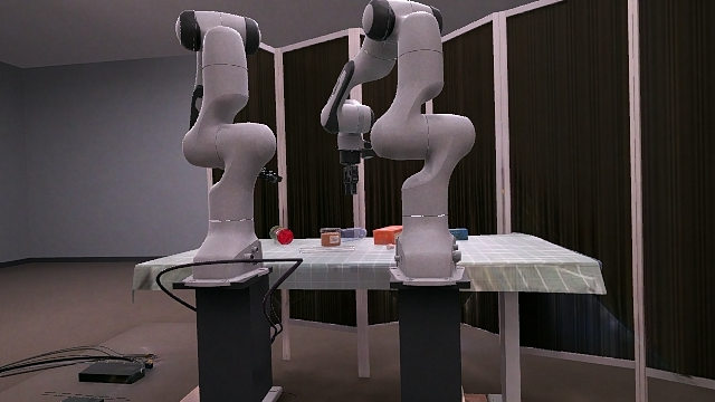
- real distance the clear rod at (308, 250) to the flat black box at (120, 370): 4.7 ft
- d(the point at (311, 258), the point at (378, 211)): 2.7 ft
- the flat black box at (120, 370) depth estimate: 7.0 ft
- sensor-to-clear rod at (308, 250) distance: 4.7 ft
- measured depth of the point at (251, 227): 3.5 ft
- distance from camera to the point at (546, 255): 4.1 ft
